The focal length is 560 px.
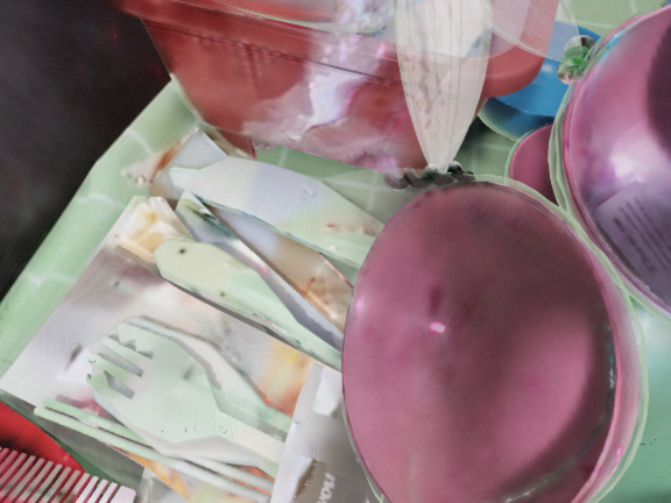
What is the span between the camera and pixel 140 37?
30.3cm

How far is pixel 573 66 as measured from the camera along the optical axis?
0.446 feet

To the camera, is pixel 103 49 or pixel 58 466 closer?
pixel 58 466

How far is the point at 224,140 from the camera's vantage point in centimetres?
30.2

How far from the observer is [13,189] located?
0.244 m

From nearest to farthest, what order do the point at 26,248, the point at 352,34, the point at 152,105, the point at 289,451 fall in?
the point at 289,451 → the point at 352,34 → the point at 26,248 → the point at 152,105

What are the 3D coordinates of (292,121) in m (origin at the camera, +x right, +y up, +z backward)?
(-0.021, 0.063, -0.270)

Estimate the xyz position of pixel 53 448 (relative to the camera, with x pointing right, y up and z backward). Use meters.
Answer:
(-0.101, -0.070, -0.198)

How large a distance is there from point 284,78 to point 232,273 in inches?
3.36

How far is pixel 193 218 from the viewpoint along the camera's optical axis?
25.9 cm

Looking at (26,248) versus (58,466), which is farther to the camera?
(26,248)

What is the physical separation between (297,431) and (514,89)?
0.140 m

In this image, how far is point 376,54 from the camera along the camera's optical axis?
198 mm

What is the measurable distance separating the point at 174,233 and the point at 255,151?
0.242 ft

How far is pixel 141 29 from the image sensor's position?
30.1 cm

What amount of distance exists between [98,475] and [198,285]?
3.13 inches

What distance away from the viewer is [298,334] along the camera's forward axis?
21.3 cm

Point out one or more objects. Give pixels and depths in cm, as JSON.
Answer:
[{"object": "pink bowl", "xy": [498, 277], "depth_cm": 12.8}]
